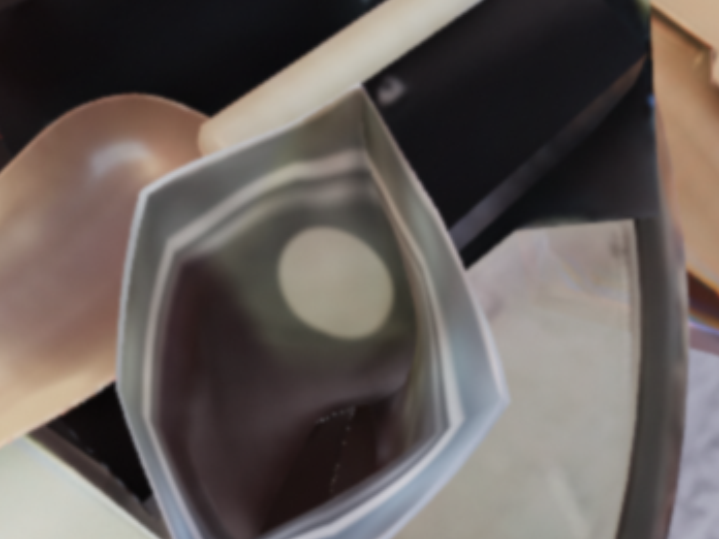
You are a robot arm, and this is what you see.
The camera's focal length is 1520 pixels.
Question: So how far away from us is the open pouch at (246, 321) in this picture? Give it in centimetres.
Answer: approximately 27.9 cm

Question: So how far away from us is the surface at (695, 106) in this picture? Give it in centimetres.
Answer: approximately 64.4 cm

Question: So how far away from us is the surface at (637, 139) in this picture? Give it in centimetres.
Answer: approximately 44.8 cm

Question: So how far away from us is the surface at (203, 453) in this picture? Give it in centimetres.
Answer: approximately 31.2 cm

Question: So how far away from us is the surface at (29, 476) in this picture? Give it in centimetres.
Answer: approximately 37.6 cm

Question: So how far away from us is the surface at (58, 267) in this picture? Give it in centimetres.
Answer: approximately 38.8 cm

